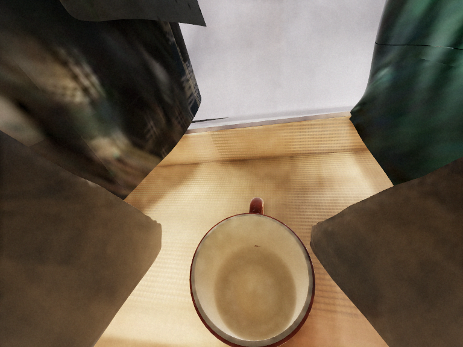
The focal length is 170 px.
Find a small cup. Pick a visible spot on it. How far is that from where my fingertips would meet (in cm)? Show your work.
Where the fingertips would meet: pixel (237, 219), depth ~ 7.7 cm
Small cup: pixel (243, 287), depth ~ 11.6 cm
Ahead = object depth - fingertip depth = 11.6 - 7.7 = 3.9 cm
Right of the fingertips ~ 0.5 cm
Down from the fingertips ~ 5.9 cm
Distance = sqrt(ahead**2 + right**2 + down**2) = sqrt(3.9**2 + 0.5**2 + 5.9**2) = 7.1 cm
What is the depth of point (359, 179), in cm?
17.8
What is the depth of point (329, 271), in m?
0.067
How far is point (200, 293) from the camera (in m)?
0.082
